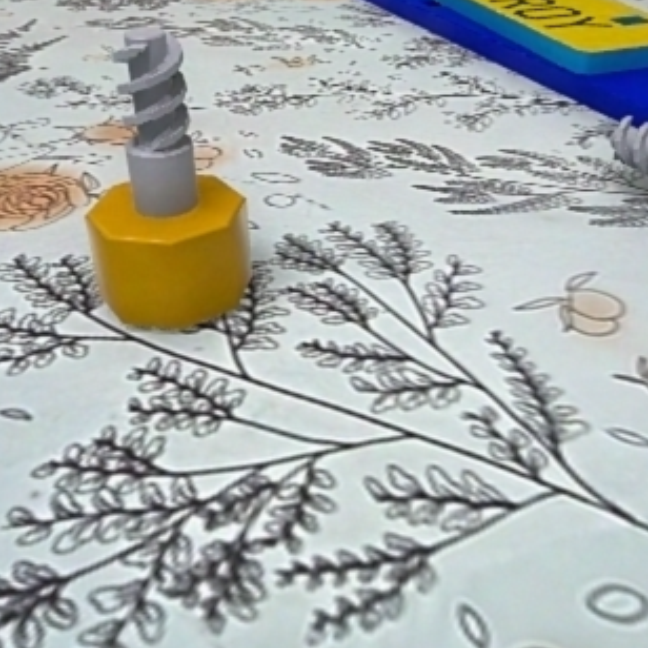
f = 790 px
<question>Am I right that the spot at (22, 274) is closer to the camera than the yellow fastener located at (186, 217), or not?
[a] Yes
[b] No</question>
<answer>[b] No</answer>
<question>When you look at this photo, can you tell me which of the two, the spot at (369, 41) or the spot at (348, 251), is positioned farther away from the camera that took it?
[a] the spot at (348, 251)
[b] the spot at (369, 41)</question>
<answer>[b] the spot at (369, 41)</answer>
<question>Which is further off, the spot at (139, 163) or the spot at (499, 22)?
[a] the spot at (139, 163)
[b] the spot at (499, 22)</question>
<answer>[b] the spot at (499, 22)</answer>
